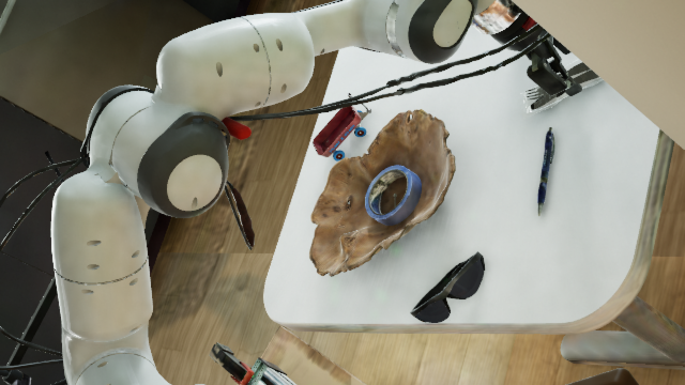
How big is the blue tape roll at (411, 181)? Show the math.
Physical span ≈ 9.4 cm
Edge pixels: (376, 220), (409, 170)
Span in pixels = sqrt((409 - 376)^2 + (220 - 170)^2) = 60 px
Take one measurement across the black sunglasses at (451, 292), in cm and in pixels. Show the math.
Physical span ≈ 12.6 cm
Edge pixels: (422, 321), (483, 261)
Span in pixels = sqrt((483 - 422)^2 + (321 - 261)^2) = 86 px
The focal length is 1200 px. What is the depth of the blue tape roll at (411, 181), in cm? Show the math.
Distance = focal length * physical span / span in pixels = 1200 * 9.4 / 60 = 188.0 cm
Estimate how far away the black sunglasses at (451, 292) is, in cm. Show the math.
Distance = focal length * physical span / span in pixels = 1200 * 12.6 / 86 = 175.8 cm
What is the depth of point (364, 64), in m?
2.158
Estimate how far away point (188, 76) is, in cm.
134.2
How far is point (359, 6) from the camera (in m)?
1.579
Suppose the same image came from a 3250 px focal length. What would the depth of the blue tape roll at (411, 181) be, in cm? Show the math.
Distance = focal length * physical span / span in pixels = 3250 * 9.4 / 60 = 509.2 cm
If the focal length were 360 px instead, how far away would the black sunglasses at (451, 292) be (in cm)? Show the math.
Distance = focal length * physical span / span in pixels = 360 * 12.6 / 86 = 52.7 cm
